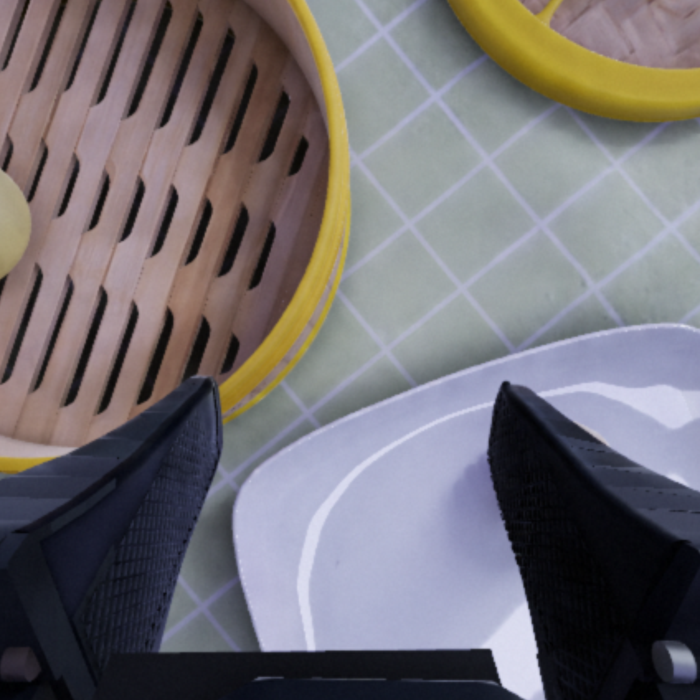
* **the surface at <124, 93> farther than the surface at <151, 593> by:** 13 cm.
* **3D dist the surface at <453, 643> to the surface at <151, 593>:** 19 cm.
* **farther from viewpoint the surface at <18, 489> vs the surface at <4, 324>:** The surface at <4, 324>.
